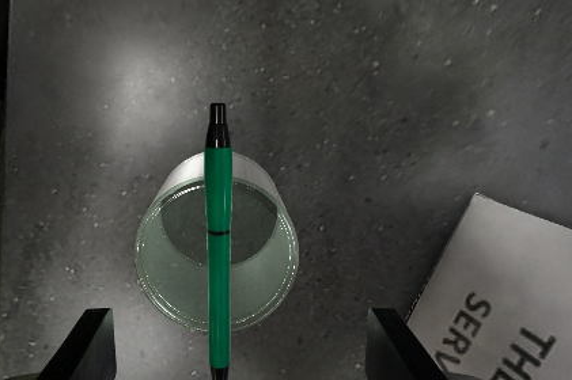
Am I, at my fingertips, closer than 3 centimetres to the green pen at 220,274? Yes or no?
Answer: No
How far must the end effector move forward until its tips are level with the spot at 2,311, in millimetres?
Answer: 150 millimetres
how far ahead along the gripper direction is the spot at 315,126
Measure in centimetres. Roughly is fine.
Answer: 16 centimetres
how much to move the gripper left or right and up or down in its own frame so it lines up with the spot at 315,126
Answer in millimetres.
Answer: Right 51 millimetres, up 49 millimetres
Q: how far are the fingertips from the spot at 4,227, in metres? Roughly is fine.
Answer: 0.22 metres
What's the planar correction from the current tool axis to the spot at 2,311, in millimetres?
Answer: Left 162 millimetres, down 77 millimetres
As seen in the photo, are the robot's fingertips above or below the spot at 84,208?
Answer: Below
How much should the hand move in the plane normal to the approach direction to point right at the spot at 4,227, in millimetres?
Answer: Left 154 millimetres, down 17 millimetres
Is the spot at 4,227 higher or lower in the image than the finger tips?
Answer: Higher
